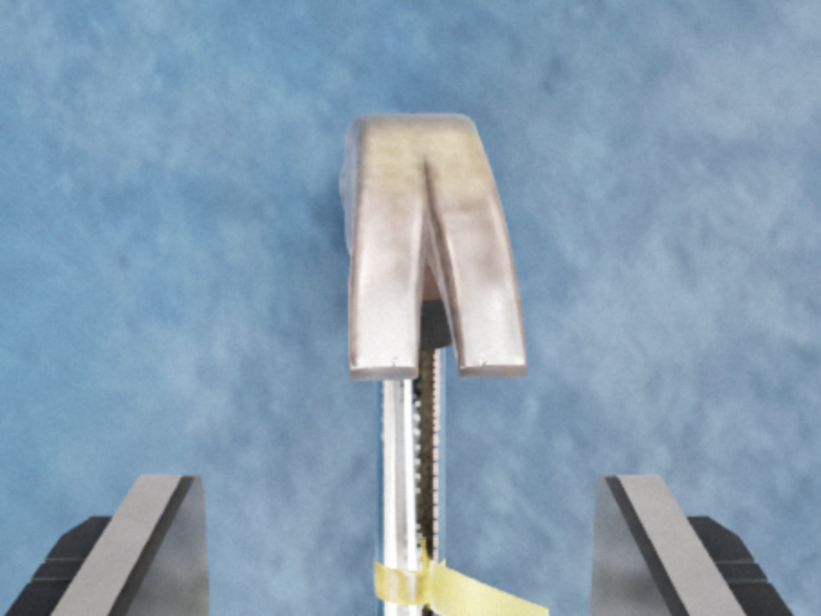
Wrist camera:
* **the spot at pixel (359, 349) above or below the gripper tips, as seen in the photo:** above
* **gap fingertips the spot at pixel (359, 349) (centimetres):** 2.7
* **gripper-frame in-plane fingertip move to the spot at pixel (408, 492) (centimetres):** right 0.1 and down 1.7
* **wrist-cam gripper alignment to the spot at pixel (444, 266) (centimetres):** right 0.6 and up 3.1
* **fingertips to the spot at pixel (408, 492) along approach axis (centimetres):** 5.7
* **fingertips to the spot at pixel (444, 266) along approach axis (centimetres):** 2.5
